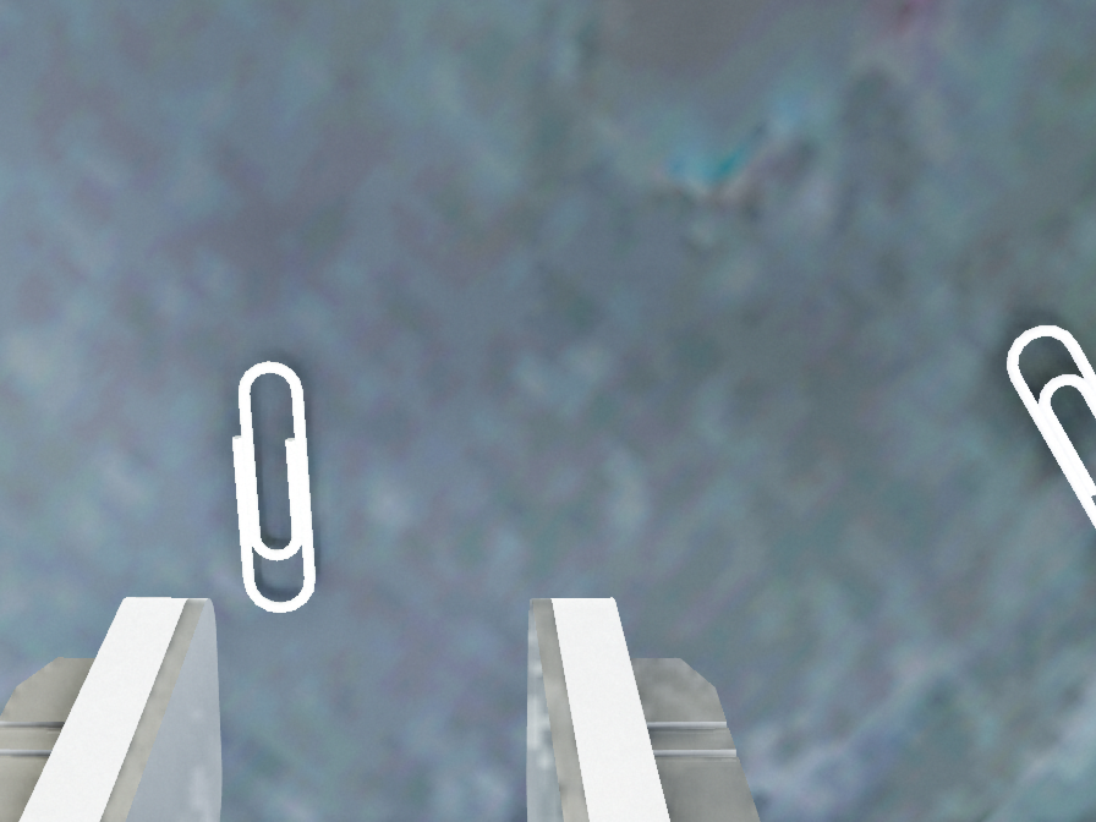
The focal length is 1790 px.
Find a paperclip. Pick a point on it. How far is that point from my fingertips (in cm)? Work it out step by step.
Where the fingertips would meet: pixel (369, 743), depth: about 14.3 cm
Paperclip: pixel (296, 462), depth: about 18.9 cm
Forward = object depth - fingertip depth = 18.9 - 14.3 = 4.6 cm
Right of the fingertips: about -1.0 cm
Down from the fingertips: about -1.9 cm
Total distance = sqrt(forward^2 + right^2 + down^2) = sqrt(4.6^2 + (-1.0)^2 + (-1.9)^2) = 5.1 cm
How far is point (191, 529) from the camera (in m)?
0.194
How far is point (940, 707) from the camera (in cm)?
19.9
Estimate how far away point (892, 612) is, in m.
0.196
